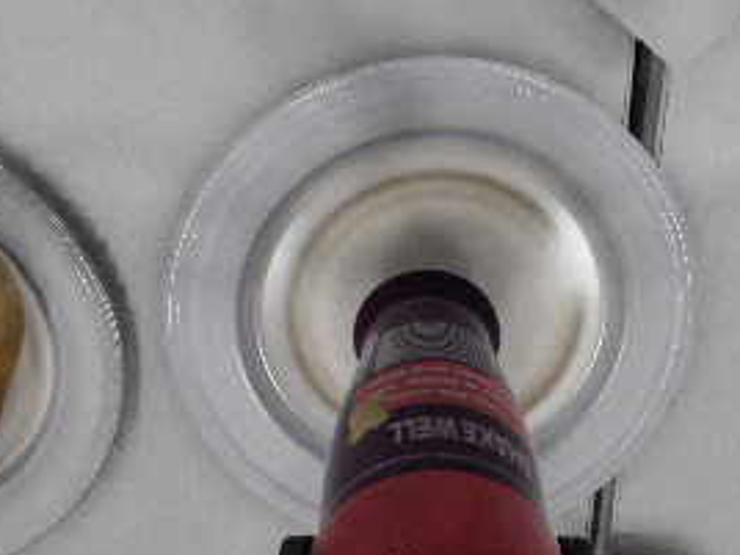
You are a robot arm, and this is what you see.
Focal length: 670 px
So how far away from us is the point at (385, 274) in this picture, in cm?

25 cm

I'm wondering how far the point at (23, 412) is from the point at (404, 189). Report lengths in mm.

167 mm

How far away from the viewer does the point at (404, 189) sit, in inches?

9 in

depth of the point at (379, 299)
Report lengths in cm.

22 cm

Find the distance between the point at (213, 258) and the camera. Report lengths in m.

0.24 m

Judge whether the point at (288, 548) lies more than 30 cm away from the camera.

nope

